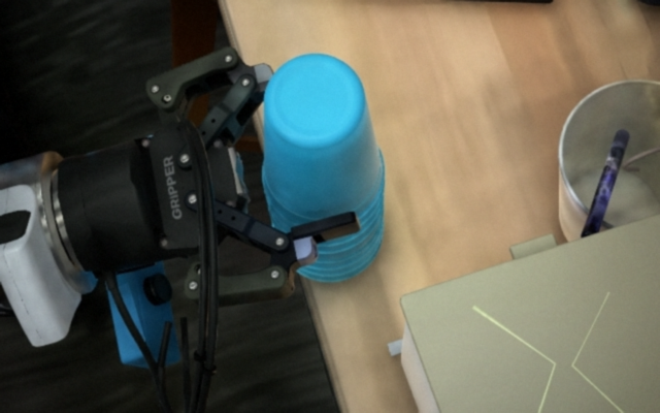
sensor-to-light blue cup seen at (x=321, y=166) distance = 0.718 m
viewer distance to pixel (x=444, y=81) = 0.957 m
camera distance difference pixel (x=120, y=33) vs pixel (x=397, y=349) = 1.198 m
closer one (pixel (x=108, y=409), pixel (x=325, y=260)) = Pixel (x=325, y=260)
